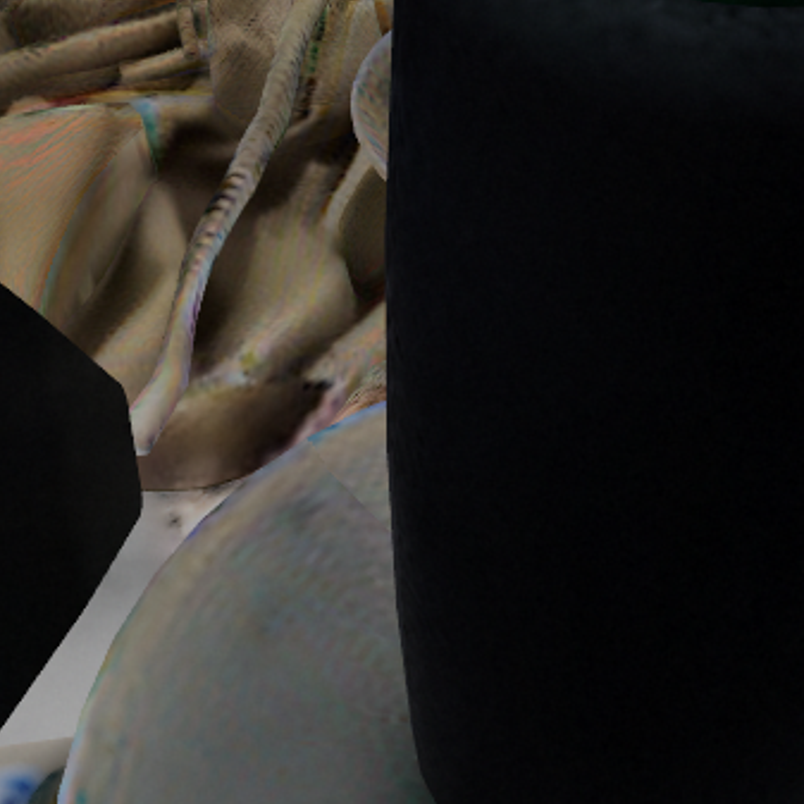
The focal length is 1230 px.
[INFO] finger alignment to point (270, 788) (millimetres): left: 32 and down: 54
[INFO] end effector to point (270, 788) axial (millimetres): 18
